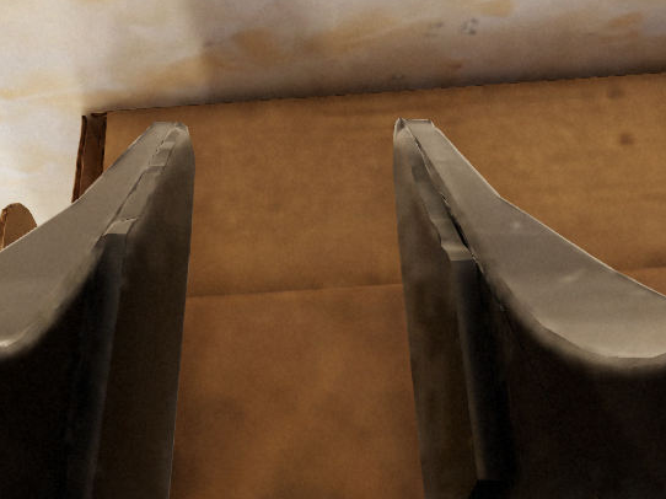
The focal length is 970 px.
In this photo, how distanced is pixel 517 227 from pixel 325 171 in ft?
0.317

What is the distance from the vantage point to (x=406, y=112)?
20.2 centimetres

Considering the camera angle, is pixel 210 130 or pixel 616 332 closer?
pixel 616 332

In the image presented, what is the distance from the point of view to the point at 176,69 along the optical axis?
0.196 metres

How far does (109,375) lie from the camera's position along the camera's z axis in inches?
3.65

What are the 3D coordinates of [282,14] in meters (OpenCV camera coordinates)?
(-0.010, -0.045, 0.185)

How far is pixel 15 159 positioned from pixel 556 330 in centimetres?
17.4

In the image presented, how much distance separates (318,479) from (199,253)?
0.053m

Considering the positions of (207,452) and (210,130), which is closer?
(207,452)

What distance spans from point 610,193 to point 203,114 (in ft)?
0.276

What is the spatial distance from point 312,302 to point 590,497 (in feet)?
0.382

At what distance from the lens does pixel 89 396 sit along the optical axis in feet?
0.298

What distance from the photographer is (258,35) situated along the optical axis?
7.45 inches

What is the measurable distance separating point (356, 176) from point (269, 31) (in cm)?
3.3

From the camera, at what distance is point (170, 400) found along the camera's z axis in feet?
0.437

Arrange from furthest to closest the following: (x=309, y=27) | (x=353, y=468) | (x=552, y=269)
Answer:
(x=309, y=27)
(x=353, y=468)
(x=552, y=269)

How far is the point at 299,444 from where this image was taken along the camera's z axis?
0.519ft

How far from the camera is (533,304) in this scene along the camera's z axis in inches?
3.17

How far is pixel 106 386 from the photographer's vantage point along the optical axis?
0.091 metres

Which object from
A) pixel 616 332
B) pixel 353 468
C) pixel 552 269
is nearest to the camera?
pixel 616 332

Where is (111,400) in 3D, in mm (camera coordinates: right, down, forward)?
(-21, 15, 94)

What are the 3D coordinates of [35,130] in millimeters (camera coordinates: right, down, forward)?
(-65, -26, 211)

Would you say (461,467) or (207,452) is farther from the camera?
(207,452)
